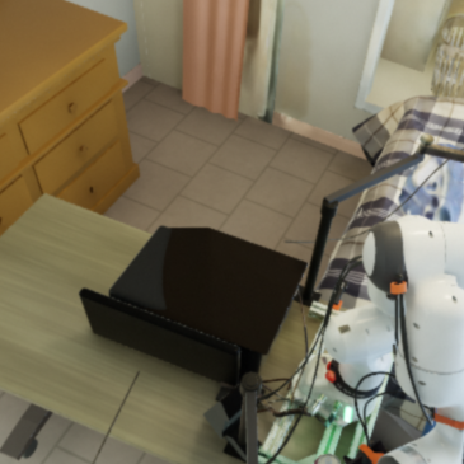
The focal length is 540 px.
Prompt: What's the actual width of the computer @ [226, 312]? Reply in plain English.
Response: Around 1.5 ft across.

